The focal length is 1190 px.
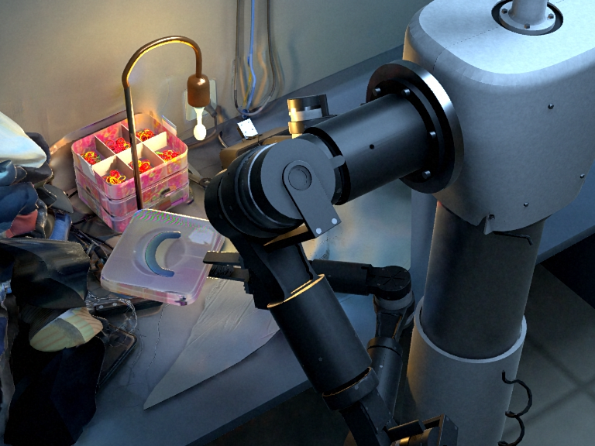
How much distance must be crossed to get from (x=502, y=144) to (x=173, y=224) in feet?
2.049

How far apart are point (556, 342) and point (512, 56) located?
5.518 ft

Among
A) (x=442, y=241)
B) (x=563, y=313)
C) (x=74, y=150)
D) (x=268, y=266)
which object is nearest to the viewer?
(x=268, y=266)

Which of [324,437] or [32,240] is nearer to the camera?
[32,240]

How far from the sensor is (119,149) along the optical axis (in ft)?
7.267

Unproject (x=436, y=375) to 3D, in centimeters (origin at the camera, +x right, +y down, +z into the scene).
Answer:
(22.1, 24.2, 188.8)

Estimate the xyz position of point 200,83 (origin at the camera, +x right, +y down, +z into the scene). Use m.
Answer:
(-0.161, -0.232, 1.971)

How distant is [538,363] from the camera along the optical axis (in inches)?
116.16

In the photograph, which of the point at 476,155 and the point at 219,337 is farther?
the point at 219,337

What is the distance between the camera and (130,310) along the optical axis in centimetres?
202.6

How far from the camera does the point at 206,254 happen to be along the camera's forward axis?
6.033ft

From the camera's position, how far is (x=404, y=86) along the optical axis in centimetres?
146.3

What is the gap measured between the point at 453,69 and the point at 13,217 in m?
0.785

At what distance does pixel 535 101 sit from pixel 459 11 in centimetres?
16.6

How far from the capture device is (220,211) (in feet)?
4.709

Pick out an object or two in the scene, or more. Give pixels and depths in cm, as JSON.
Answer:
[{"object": "black phone", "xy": [114, 359], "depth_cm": 193.9}, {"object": "dark glossy cloth", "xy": [34, 281], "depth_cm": 181.8}, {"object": "light grey cloth", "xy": [211, 350], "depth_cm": 196.3}, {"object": "copper desk lamp", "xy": [200, 91], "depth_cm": 197.7}]

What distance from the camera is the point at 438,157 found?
57.51 inches

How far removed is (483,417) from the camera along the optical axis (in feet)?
6.361
